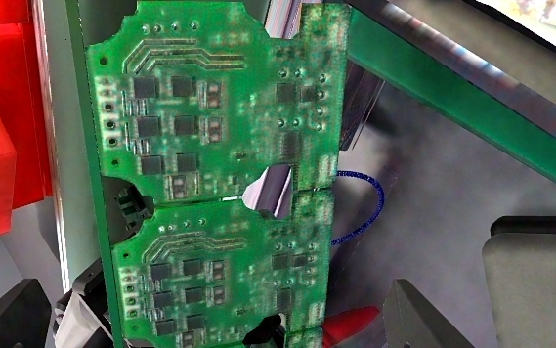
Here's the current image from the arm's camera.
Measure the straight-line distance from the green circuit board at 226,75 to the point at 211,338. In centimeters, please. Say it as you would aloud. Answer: ten centimetres
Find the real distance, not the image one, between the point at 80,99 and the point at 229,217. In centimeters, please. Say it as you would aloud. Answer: six centimetres
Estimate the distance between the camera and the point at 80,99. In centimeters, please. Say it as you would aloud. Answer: eleven centimetres
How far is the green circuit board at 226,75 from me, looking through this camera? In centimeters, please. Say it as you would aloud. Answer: thirteen centimetres
